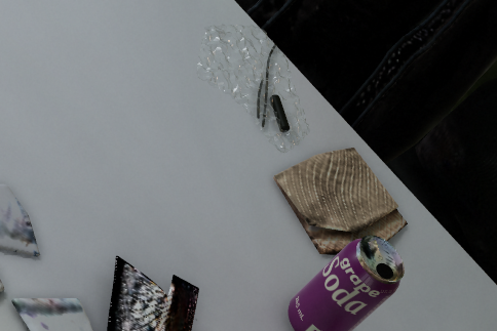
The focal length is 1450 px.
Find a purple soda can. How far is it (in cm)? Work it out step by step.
Location: (359, 261)
Edge pixels: (323, 267), (369, 315)
Span in the image = sqrt((369 - 323)^2 + (315 - 267)^2) = 66 px
Real span: about 6.5 cm
Depth = focal length * real span / span in the image = 1450 * 6.5 / 66 = 142.8 cm
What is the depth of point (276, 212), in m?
1.542
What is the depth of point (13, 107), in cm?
139.3
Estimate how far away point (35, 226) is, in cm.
132.2
